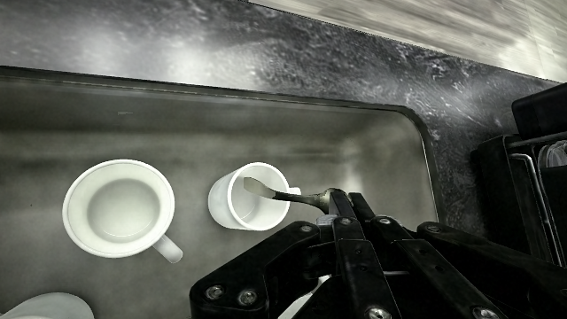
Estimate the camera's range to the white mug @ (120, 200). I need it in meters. approximately 0.294 m
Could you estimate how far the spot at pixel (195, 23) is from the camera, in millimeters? approximately 223 mm
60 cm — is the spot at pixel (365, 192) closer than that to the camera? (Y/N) Y
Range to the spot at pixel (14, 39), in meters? approximately 0.166 m
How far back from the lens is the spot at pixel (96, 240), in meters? approximately 0.247 m
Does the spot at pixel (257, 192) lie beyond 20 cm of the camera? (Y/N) Y
